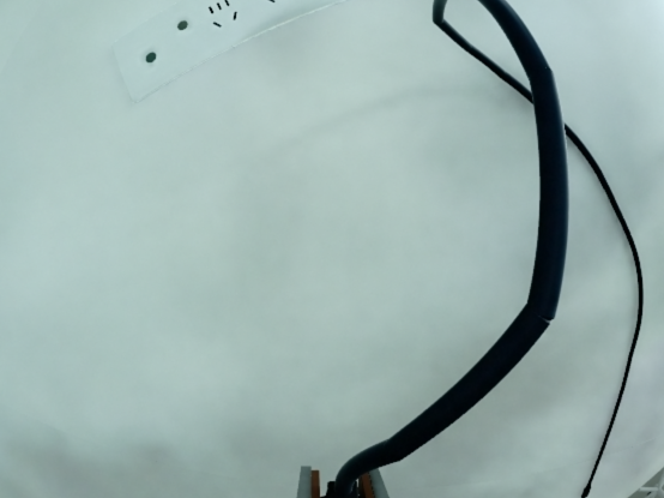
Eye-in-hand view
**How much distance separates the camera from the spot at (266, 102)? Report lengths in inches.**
Its depth is about 8.5 inches.

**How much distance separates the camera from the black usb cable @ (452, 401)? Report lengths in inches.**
Its depth is about 2.2 inches.

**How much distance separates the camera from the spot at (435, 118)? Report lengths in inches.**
Its depth is about 8.8 inches.

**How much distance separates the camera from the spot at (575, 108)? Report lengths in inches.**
Its depth is about 8.8 inches.

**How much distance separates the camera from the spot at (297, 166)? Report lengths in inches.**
Its depth is about 8.8 inches.

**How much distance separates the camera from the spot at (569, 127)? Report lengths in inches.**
Its depth is about 8.7 inches.

